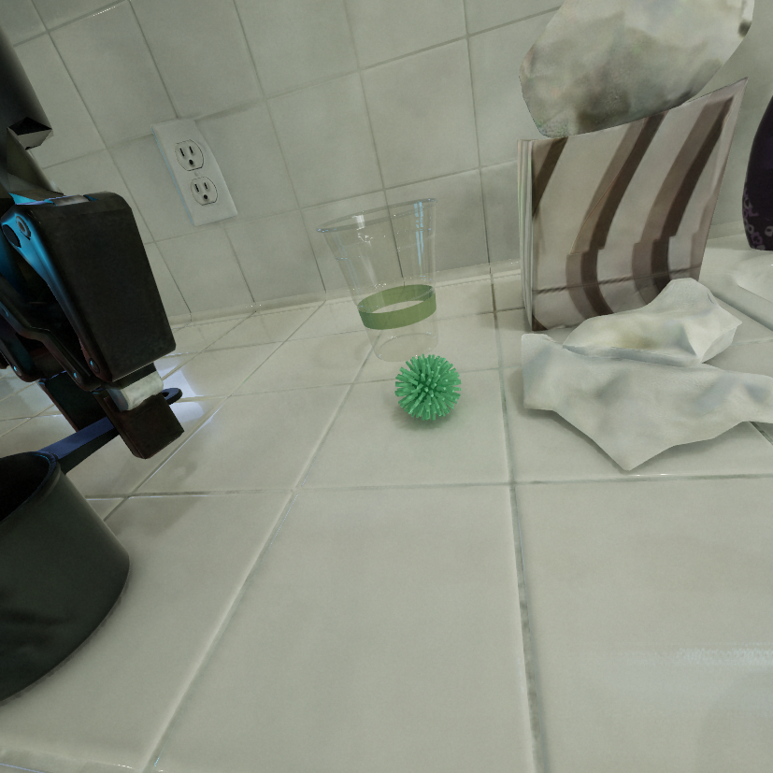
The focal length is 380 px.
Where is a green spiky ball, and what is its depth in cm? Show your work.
Position in the image: (430, 393)
Endpoints: (395, 385), (461, 389)
Apparent size = √((461 - 395)² + (389 - 385)²) = 66 px
Physical size ≈ 3.8 cm
Depth = focal length · physical size / apparent size = 380 · 3.8 / 66 = 21.9 cm
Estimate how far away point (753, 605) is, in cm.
11.6
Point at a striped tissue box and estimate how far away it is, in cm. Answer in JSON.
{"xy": [622, 238], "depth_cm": 26.0}
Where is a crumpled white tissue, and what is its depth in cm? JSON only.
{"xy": [578, 391], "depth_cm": 20.6}
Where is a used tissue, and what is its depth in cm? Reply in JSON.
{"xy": [656, 333], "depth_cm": 22.2}
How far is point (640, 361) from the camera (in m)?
0.21
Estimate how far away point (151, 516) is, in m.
0.21
